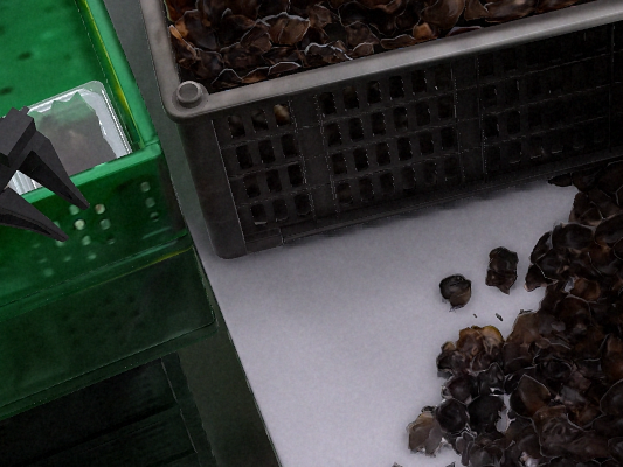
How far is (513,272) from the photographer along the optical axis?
7.845 feet

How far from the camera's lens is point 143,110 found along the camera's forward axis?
2.374 m

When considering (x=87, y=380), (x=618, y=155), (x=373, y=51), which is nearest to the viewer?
(x=373, y=51)

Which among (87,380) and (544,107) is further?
(87,380)

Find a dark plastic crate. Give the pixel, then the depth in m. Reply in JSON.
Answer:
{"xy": [205, 118], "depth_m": 2.187}

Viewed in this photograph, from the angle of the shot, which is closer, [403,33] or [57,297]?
[403,33]

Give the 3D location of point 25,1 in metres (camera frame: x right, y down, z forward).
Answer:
(-0.318, -0.258, 2.683)

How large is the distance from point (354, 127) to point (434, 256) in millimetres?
193

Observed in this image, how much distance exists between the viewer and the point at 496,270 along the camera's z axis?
2.400 m

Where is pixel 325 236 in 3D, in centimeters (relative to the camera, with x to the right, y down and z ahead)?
(1.4, 0.3, 244.8)

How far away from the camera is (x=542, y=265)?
238.0cm

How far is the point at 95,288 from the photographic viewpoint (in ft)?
8.318

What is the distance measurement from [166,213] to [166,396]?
21.93 inches

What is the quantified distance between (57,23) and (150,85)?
0.177 m

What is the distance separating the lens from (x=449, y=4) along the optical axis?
2229 millimetres

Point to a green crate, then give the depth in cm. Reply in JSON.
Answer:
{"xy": [9, 378], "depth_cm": 263.1}

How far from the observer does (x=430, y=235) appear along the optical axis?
2.437m

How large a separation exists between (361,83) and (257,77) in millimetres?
100

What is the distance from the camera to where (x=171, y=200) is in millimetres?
2432

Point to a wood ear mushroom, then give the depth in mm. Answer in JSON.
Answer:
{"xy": [490, 340], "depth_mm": 2365}
